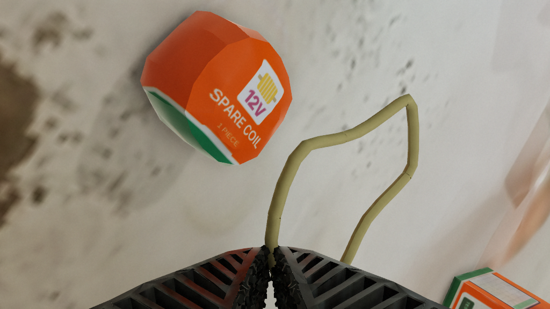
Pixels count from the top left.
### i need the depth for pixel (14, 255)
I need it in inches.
5.6 in

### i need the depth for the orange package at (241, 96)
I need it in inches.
5.3 in

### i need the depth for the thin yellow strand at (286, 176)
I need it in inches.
3.5 in

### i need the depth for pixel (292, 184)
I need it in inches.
8.2 in

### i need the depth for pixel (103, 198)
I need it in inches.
6.1 in

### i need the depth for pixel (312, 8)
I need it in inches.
7.0 in

